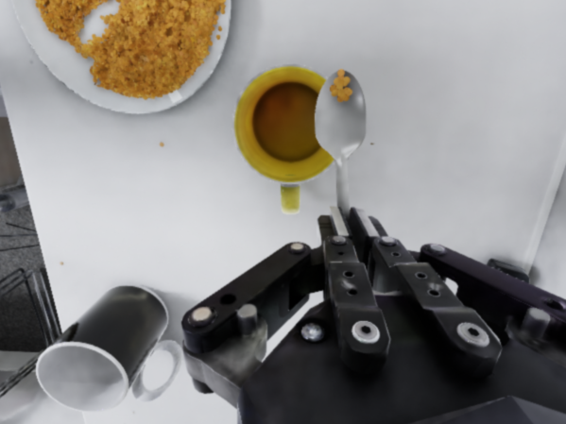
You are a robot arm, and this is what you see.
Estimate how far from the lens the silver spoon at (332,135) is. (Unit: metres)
Around 0.183 m.

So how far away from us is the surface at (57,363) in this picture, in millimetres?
Roughly 310 mm from the viewpoint.

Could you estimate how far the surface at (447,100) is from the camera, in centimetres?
It's 29.0 cm away.

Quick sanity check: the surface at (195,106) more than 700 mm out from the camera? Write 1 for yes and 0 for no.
0

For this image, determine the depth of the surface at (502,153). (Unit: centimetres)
The surface at (502,153) sits about 30.5 cm away.

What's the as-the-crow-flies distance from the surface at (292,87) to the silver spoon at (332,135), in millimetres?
That's roughly 127 mm.

